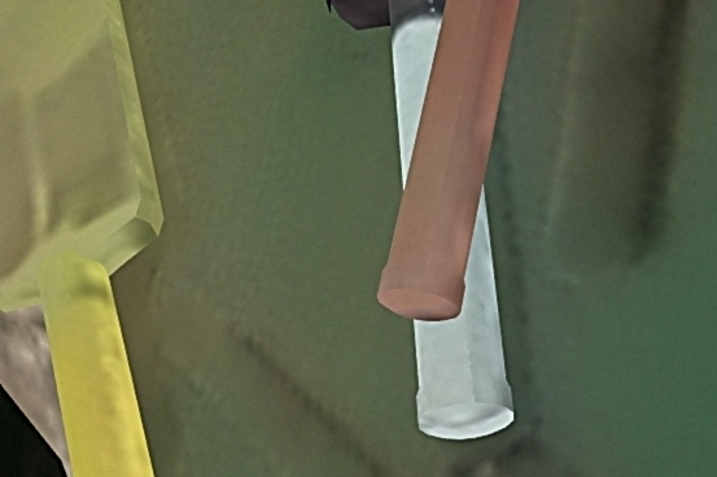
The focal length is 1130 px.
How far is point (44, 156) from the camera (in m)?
0.601
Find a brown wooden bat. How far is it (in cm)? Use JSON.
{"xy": [484, 8], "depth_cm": 42.8}
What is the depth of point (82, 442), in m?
0.493
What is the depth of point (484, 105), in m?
0.418
